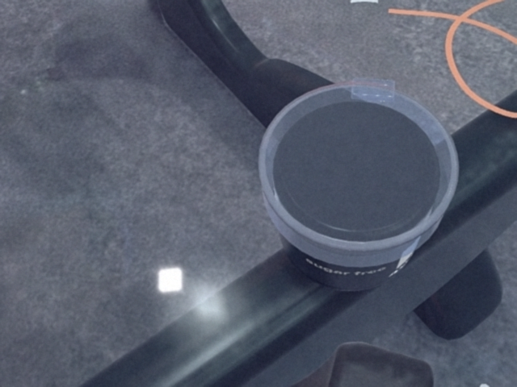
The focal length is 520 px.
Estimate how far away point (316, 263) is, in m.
0.197
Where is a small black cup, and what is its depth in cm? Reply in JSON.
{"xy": [366, 198], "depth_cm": 17.3}
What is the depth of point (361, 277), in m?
0.200
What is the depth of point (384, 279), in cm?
20.9
